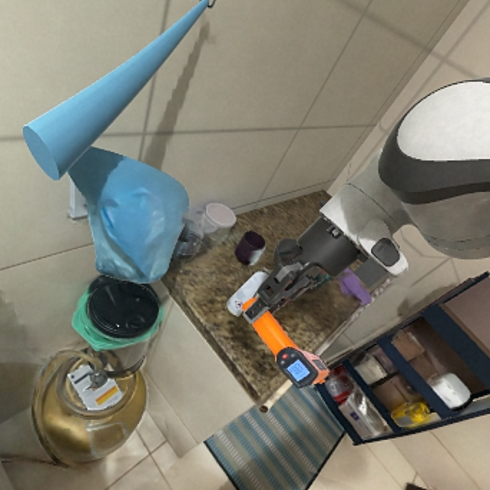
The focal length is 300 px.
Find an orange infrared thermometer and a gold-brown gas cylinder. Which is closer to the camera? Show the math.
Orange infrared thermometer: pixel (305, 366), depth ≈ 40.6 cm
Gold-brown gas cylinder: pixel (96, 409), depth ≈ 97.6 cm
Depths: 40.6 < 97.6
Closer: orange infrared thermometer
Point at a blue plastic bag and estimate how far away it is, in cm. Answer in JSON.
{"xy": [152, 222], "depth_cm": 55.1}
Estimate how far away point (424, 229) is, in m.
0.297
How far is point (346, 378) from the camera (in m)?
1.688
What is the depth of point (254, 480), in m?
1.419
